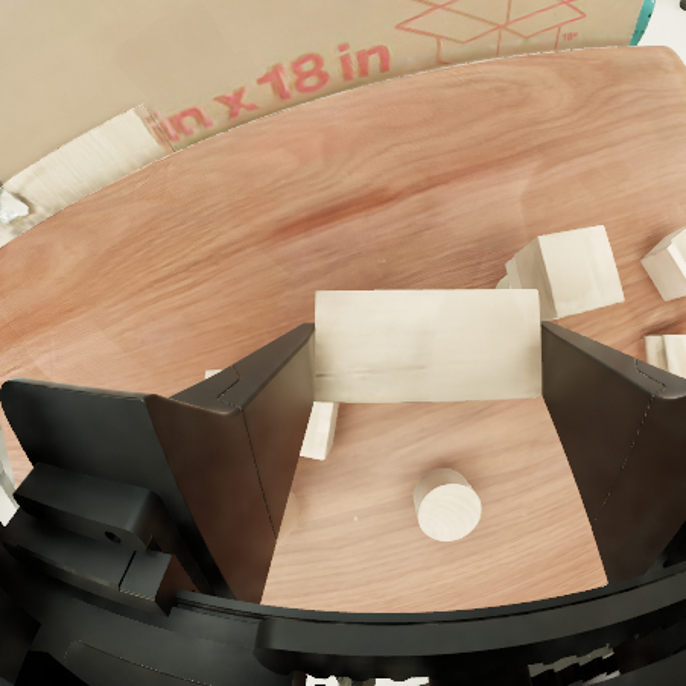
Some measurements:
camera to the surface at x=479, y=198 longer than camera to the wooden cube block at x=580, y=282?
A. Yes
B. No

A

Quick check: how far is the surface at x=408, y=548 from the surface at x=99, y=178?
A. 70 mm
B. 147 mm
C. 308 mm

C

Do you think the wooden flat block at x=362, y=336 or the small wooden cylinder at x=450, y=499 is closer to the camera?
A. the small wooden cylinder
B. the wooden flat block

B

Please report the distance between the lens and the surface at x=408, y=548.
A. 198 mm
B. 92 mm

A

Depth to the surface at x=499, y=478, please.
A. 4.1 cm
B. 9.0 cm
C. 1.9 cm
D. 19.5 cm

D

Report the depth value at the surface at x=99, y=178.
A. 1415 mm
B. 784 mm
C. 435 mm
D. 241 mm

D

